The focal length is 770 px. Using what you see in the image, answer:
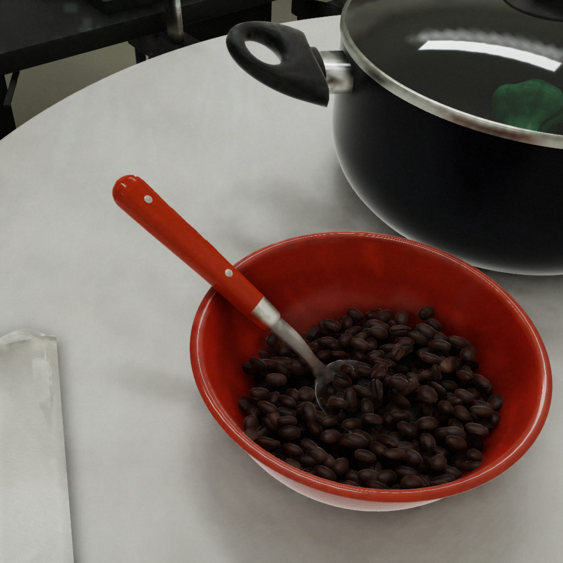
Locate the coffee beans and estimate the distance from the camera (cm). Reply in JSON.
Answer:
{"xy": [404, 404], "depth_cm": 36.3}

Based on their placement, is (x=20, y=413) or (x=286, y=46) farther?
(x=286, y=46)

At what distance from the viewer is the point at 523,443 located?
12.25 inches

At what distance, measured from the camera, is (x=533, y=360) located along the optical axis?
13.80 inches

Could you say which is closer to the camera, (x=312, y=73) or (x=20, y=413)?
(x=20, y=413)

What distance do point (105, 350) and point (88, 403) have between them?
0.118 feet

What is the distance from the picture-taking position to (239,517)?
0.343 m

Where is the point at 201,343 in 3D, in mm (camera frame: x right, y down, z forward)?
(-36, 28, 343)

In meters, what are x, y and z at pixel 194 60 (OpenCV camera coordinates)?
(-0.075, -0.190, 0.663)

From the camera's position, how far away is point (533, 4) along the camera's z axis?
44.6cm

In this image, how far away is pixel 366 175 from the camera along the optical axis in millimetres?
471

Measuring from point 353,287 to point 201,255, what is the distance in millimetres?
97

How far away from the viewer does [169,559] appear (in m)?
0.326

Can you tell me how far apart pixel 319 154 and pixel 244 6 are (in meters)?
0.269

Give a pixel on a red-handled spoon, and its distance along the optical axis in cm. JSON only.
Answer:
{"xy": [193, 243], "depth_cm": 35.7}

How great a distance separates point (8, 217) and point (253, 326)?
0.645 ft

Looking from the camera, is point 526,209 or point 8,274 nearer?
point 526,209

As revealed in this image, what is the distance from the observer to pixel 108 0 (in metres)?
0.684

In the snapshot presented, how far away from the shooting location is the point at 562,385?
412mm
